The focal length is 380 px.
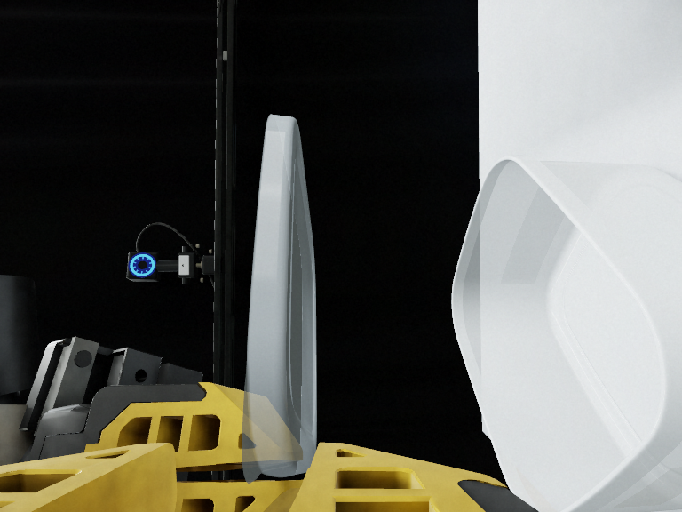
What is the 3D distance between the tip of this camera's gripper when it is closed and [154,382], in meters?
0.121

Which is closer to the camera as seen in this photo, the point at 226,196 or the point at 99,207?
the point at 226,196

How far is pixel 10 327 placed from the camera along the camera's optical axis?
7.40 inches

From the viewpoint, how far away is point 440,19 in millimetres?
1019

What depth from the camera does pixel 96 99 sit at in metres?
0.961

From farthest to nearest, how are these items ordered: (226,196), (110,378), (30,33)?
(30,33), (226,196), (110,378)

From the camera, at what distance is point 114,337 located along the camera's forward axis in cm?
99.1

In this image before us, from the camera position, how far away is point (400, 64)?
1034 mm

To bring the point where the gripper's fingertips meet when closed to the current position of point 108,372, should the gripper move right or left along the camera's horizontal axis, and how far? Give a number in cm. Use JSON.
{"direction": "left", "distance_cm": 8.4}

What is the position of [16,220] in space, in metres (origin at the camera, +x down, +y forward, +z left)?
(-0.092, 0.970, 0.827)

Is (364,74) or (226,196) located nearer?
(226,196)

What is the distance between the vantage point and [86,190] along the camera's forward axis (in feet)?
3.245

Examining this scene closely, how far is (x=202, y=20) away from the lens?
98.6cm

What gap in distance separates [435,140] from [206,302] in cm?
73.0

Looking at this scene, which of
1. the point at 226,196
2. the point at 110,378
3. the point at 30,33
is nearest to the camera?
the point at 110,378

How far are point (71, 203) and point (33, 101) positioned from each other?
0.262 meters

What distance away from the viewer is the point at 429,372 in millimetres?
1004

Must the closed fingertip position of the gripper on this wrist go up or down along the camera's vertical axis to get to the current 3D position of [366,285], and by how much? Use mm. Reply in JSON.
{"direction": "down", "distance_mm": 35}

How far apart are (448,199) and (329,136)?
361 millimetres

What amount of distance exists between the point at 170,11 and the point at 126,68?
0.627 feet

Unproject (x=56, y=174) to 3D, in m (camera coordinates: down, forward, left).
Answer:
(-0.207, 0.968, 0.724)

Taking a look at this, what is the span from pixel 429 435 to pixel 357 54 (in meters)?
1.035

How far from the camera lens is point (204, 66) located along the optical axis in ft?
3.308

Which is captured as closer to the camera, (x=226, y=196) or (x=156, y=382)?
(x=156, y=382)

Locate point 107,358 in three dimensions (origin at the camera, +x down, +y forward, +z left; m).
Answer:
(0.046, 0.170, 0.104)

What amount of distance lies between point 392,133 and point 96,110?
2.518 feet

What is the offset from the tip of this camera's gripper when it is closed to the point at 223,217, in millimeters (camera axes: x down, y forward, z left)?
(-133, 824, 260)
